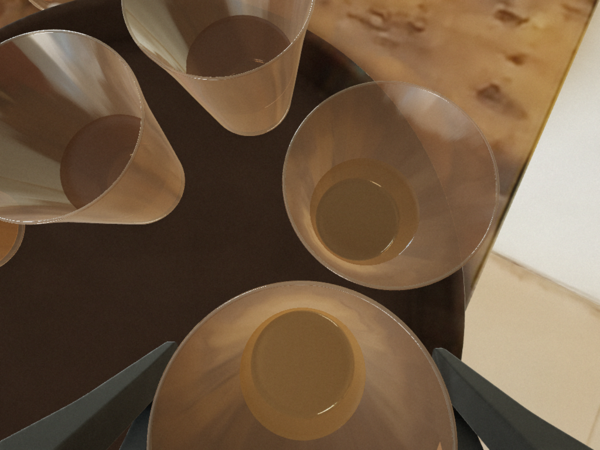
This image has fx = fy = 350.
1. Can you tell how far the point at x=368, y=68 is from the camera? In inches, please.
8.9 inches
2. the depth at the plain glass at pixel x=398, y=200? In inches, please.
7.1 inches
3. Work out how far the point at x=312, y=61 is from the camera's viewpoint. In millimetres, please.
210 millimetres
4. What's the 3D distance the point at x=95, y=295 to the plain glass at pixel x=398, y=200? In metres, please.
0.180 metres
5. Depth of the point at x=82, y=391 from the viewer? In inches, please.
7.7 inches
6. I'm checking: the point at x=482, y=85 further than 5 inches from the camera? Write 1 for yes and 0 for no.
1
